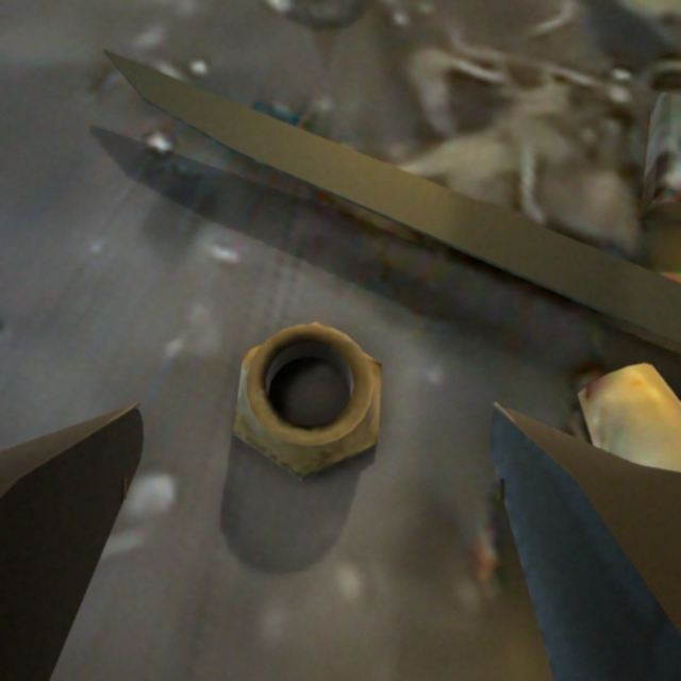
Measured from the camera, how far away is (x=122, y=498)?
8.2 cm

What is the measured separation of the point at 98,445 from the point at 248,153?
7.4cm

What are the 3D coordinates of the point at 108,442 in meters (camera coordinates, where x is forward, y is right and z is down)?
(0.078, -0.027, 0.012)

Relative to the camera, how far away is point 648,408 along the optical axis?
0.111 m

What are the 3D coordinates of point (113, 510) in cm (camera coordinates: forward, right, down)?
(7.9, -2.7, 2.0)

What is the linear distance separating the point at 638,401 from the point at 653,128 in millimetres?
63

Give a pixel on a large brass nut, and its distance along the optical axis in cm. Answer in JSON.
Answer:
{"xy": [311, 446], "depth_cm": 10.8}

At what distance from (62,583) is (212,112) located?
0.319 ft

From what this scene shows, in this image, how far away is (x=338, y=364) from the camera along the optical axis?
4.65 inches

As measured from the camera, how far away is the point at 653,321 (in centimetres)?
12.0

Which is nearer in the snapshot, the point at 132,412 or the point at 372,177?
the point at 132,412

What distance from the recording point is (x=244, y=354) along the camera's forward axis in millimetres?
121

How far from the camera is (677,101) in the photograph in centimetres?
13.7

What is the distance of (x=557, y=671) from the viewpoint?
0.200ft

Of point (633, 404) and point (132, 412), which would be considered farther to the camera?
point (633, 404)

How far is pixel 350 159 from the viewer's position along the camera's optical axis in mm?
131

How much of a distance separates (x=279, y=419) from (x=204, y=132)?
61 millimetres

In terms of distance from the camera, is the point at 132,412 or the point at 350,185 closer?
the point at 132,412
